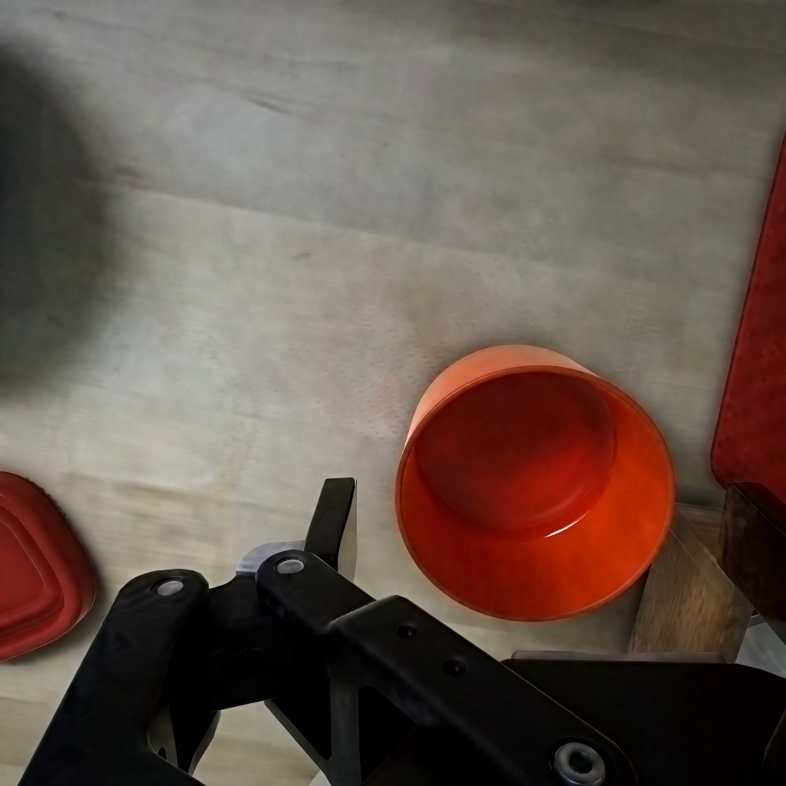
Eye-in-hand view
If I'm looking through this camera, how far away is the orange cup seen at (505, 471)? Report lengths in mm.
214 mm
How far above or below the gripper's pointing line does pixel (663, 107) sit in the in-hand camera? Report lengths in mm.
up by 98 mm
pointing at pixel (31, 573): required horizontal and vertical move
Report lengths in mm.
left by 165 mm; down by 57 mm
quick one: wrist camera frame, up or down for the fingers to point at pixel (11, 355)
up
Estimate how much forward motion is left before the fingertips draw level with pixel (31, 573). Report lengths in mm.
51 mm
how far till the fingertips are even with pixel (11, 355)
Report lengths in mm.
58 mm
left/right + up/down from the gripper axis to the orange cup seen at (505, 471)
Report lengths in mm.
right by 1 mm; down by 13 mm
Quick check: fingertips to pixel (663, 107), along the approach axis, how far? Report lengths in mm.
58 mm
